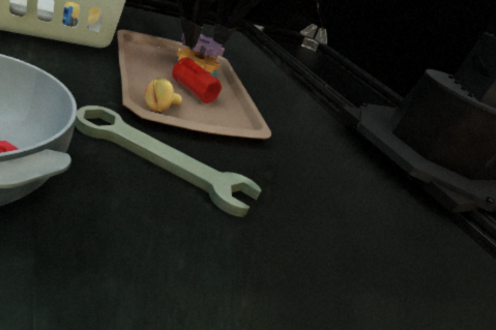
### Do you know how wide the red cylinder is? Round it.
3 centimetres.

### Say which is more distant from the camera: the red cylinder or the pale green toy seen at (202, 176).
The red cylinder.

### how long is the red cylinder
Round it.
6 centimetres.

